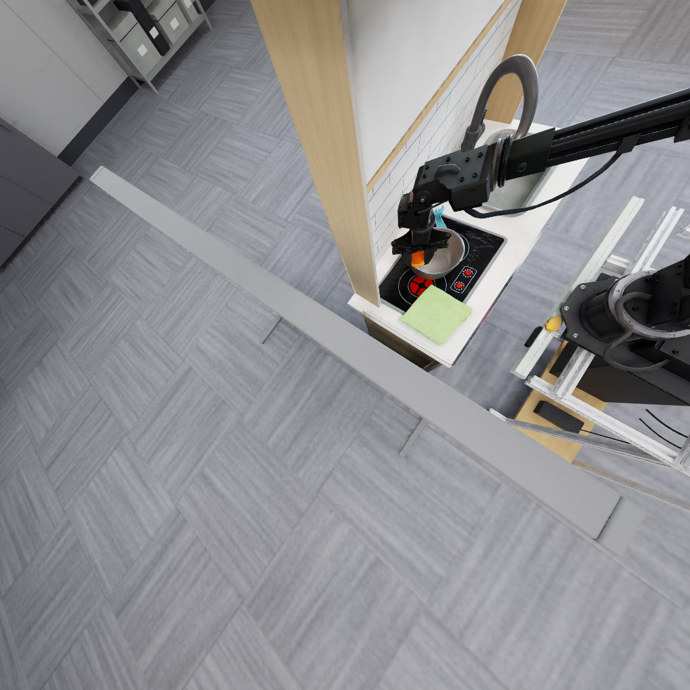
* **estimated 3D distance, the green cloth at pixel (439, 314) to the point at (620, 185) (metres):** 1.55
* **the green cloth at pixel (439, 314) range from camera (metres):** 0.45
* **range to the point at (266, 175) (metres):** 1.62
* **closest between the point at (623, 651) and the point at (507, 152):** point at (507, 152)
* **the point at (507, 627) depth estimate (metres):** 0.78
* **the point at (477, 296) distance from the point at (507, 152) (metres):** 0.30
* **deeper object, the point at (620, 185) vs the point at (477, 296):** point at (620, 185)
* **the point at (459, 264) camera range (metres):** 0.48
